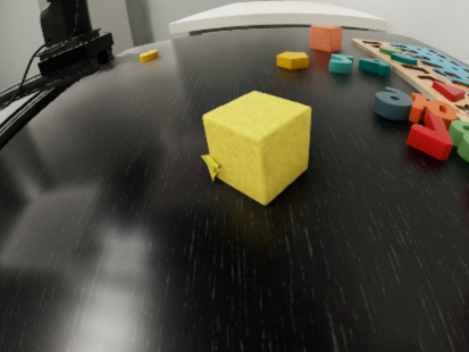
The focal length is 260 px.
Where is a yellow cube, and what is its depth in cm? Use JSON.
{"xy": [261, 142], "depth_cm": 9.1}
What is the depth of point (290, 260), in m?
0.092
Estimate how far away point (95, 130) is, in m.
0.182
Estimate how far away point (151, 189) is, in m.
0.124
